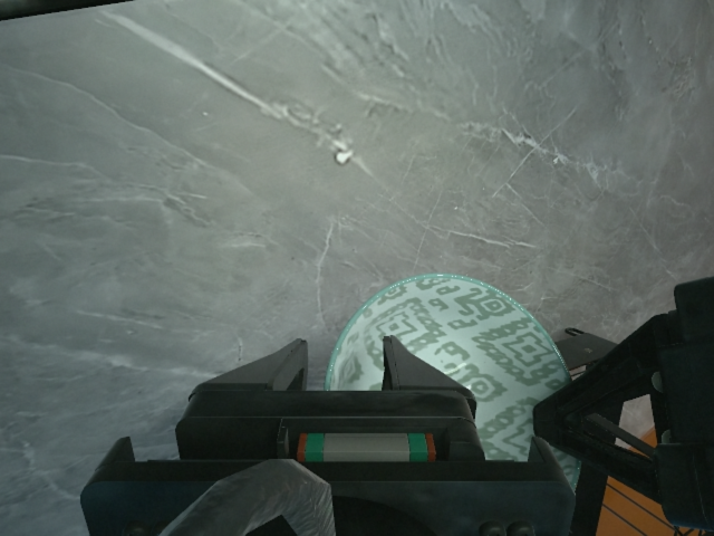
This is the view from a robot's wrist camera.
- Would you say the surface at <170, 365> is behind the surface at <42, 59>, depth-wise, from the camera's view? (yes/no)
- yes
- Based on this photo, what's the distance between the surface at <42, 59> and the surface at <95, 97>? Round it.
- Looks like 1 inch.
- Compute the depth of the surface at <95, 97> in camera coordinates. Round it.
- Depth: 10 inches.
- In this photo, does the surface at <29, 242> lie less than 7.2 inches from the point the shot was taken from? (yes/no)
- no
